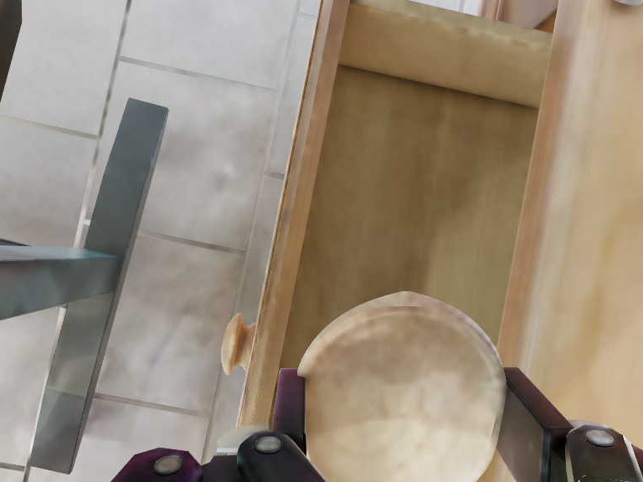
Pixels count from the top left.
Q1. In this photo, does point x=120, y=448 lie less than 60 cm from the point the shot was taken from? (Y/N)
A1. N

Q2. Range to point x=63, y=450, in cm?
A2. 94.4 cm

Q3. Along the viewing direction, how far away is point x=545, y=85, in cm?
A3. 28.8 cm

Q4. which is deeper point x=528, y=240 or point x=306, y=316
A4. Point x=306, y=316

